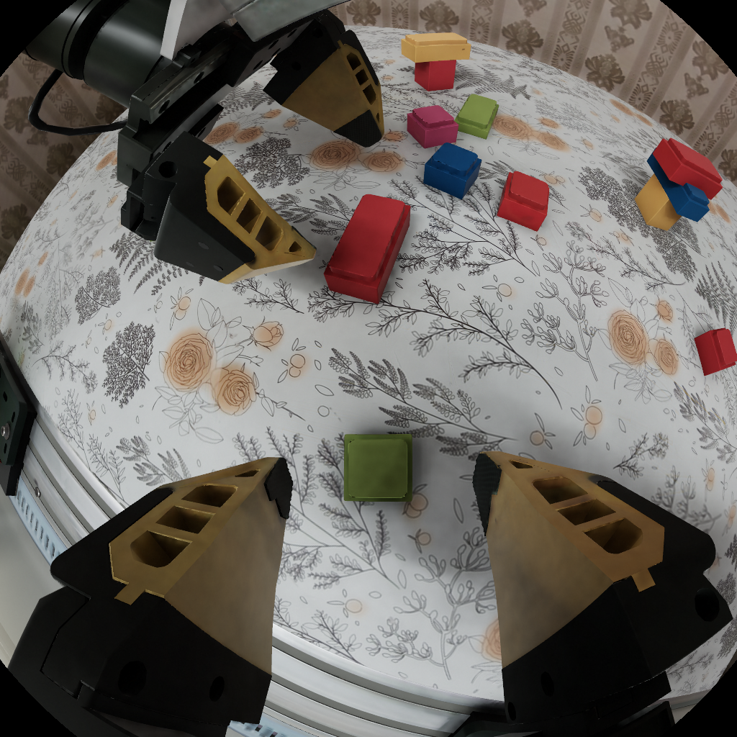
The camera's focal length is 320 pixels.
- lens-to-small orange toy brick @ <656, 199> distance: 6.7 inches
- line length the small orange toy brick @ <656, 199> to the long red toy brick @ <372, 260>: 10.2 inches
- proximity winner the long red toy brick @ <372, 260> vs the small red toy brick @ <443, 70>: the long red toy brick
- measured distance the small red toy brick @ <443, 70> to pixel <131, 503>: 18.3 inches
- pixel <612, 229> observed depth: 7.6 inches
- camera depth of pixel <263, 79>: 11.2 inches
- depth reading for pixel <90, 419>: 7.1 inches
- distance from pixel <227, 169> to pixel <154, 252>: 2.3 inches
